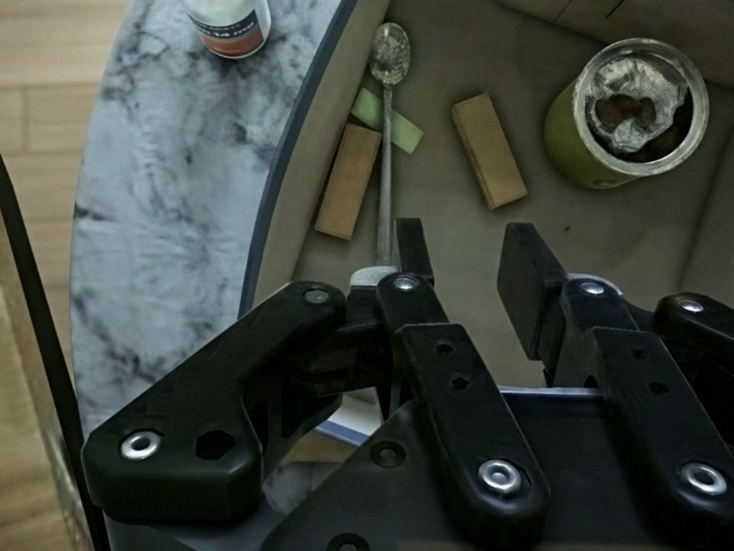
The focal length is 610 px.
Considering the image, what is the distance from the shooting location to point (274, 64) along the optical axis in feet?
1.422

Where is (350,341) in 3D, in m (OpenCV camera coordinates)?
(-0.003, 0.013, 0.121)

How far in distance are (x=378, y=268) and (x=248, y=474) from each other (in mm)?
71

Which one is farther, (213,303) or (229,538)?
(213,303)

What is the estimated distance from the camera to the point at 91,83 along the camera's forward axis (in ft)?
3.830

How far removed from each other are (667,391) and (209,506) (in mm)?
68

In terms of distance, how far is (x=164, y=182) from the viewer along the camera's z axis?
428mm

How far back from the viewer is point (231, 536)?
0.079 metres

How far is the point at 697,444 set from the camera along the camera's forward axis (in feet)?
0.263

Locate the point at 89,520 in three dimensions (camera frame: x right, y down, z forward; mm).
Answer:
(-196, 172, 429)

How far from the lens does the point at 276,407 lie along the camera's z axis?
0.108 metres

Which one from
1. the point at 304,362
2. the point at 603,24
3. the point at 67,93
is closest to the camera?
the point at 304,362

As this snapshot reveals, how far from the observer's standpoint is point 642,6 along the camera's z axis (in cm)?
38.6

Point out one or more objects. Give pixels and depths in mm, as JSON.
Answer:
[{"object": "round container", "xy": [625, 151], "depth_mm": 400}, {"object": "metal utensil", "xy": [385, 68], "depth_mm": 432}, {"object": "wooden block", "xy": [335, 201], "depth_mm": 414}, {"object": "almond", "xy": [609, 120], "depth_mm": 385}]

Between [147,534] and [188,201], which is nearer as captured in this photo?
[147,534]

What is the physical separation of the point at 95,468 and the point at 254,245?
239mm

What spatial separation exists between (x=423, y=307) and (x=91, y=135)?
1.263 ft

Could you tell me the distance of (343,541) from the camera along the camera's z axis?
0.072m
